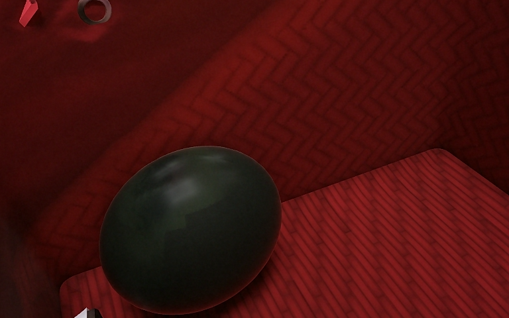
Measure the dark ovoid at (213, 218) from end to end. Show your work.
Actual span ≈ 7.0 cm
Endpoints: (104, 273), (276, 187)
Span in pixels = √((276 - 104)² + (273 - 187)²) = 192 px
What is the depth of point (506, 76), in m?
0.209
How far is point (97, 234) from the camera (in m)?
0.192
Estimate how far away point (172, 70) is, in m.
0.170
